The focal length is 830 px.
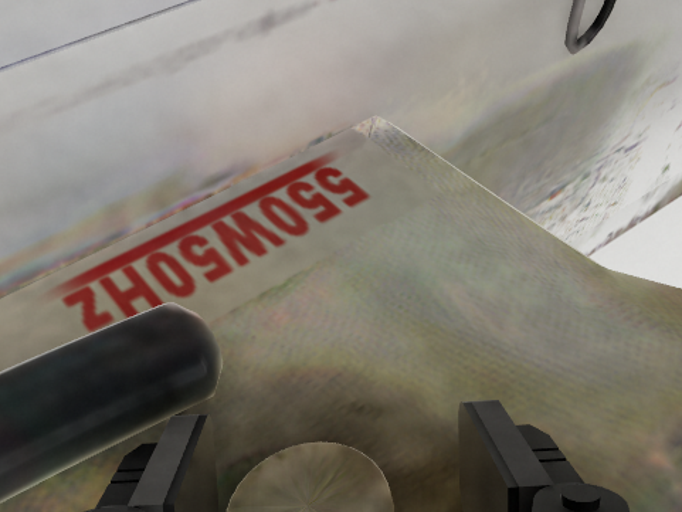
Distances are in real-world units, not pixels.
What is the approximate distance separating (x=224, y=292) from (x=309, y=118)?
7.3 cm

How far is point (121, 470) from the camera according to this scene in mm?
136

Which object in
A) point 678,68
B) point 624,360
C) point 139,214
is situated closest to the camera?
point 624,360

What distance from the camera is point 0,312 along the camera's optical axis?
0.673 feet

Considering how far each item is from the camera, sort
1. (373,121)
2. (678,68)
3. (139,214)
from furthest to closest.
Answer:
(678,68) → (373,121) → (139,214)

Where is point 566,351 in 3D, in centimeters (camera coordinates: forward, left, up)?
(19.2, -5.2, -2.2)

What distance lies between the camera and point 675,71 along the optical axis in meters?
0.393

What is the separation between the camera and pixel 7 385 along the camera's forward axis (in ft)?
0.463

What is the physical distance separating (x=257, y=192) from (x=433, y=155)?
0.176ft

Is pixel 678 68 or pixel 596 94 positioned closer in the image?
pixel 596 94

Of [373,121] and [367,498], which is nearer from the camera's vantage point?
[367,498]

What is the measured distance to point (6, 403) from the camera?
0.139 metres

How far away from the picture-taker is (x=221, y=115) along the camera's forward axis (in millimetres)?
233

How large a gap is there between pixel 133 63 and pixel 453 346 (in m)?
0.105

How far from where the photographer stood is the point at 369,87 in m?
0.265

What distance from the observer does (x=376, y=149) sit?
0.818ft

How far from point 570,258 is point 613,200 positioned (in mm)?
232

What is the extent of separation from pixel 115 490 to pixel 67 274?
0.323 ft

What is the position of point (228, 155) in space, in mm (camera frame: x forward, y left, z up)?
(243, 33, 30)

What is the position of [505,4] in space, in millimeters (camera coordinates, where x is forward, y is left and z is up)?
(285, -57, 86)

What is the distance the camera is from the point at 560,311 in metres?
0.200

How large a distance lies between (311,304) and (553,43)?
0.170 m

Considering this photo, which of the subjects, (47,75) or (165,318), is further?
(47,75)
